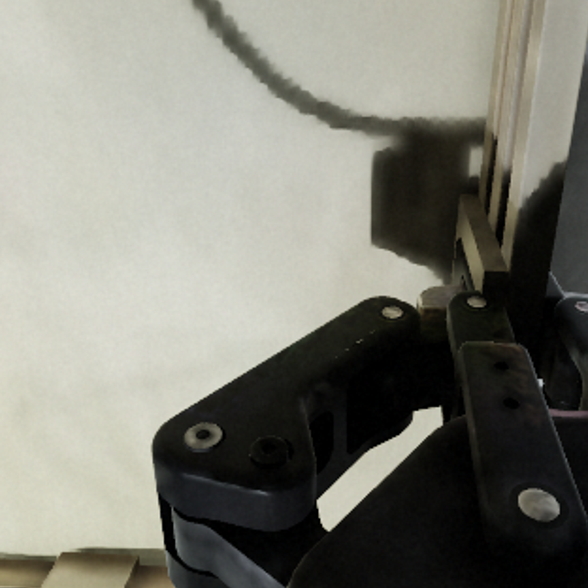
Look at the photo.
Depth ordering question: the spot at pixel (300, 526) in front of the spot at pixel (230, 326) relative to the camera? Yes
what depth is the spot at pixel (323, 370) at
Round it. Tell me briefly. Approximately 11 cm.
Is the spot at pixel (223, 2) nearer to the camera than the spot at pixel (359, 426), or the other way round? Answer in a sentence. The spot at pixel (359, 426) is closest.
